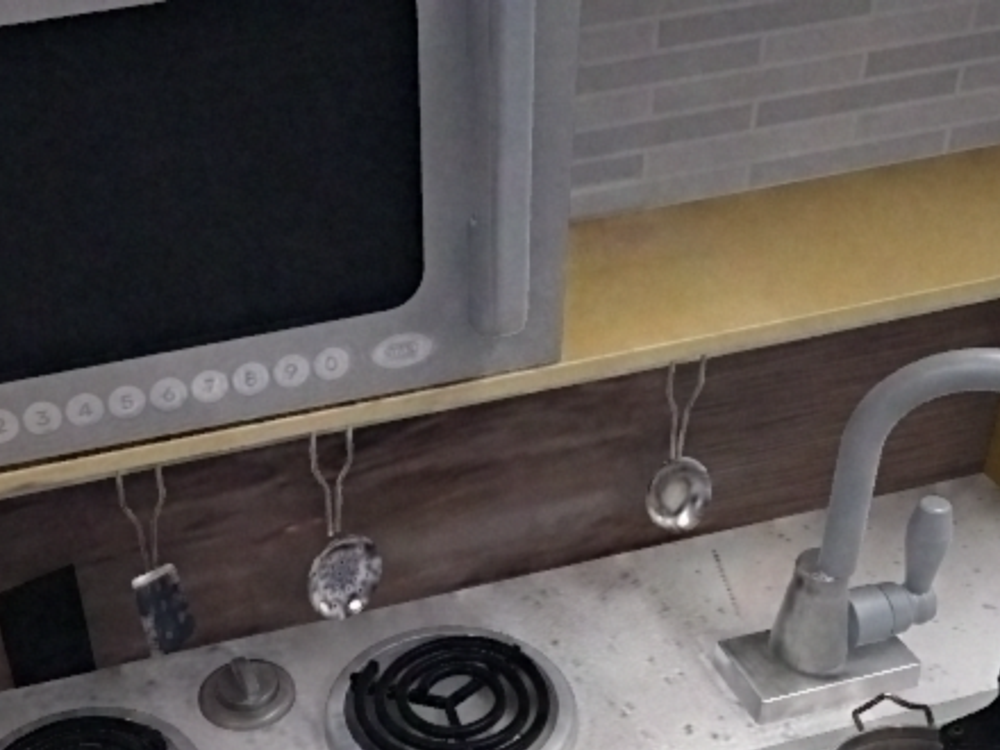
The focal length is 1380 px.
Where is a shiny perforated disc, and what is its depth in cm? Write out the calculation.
Location: (357, 601)
Edge pixels: (325, 615), (364, 536)
Size in pixels = √((364 - 325)² + (615 - 536)²) = 88 px
Real size ≈ 4.7 cm
Depth = focal length · real size / size in pixels = 1380 · 4.7 / 88 = 73.7 cm
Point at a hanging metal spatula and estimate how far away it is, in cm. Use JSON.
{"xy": [155, 644], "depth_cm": 71.2}
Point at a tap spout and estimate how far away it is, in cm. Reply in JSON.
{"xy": [996, 367], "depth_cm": 60.4}
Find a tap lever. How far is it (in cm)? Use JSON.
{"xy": [923, 528], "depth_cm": 70.0}
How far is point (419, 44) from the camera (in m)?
0.474
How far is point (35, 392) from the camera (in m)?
0.514
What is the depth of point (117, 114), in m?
0.469
